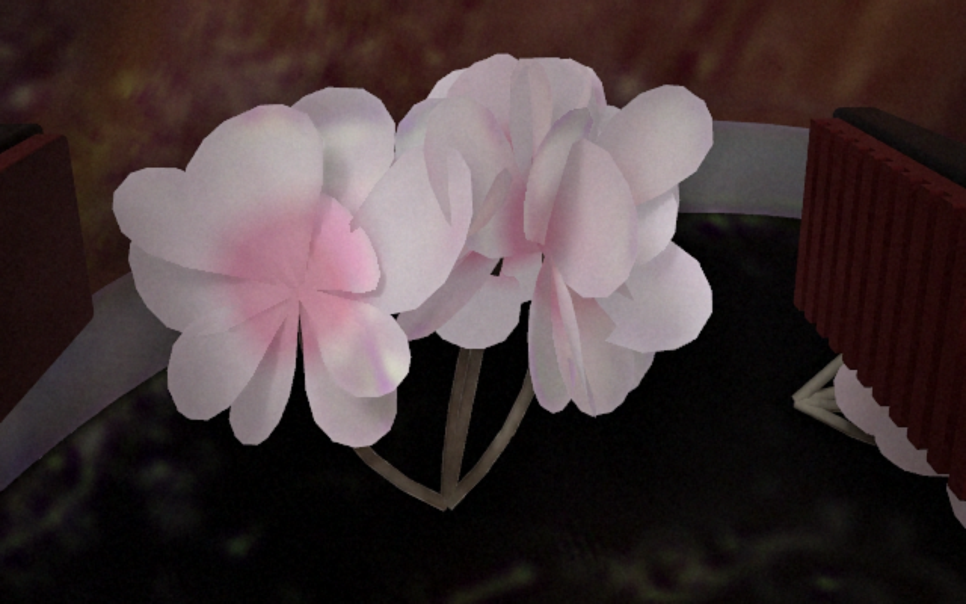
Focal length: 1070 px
Measure the gap from the fingertips to the point at (767, 382). Answer in centimeters.
Answer:
6.0 cm
Homework: in the wrist camera image, how far above or below the gripper axis is the point at (849, 26), in centimeters?
Answer:
1.5 cm up
Move the end effector until it points at the point at (581, 35) — how far in each direction, sideways and vertical, in centimeters?
Answer:
2.0 cm right / 1.4 cm up
Side offset from my fingertips to the point at (849, 26), in centimeters?
Answer:
6.2 cm right
i need the depth for the point at (849, 26)
Answer in centimeters.
Answer:
16.4 cm
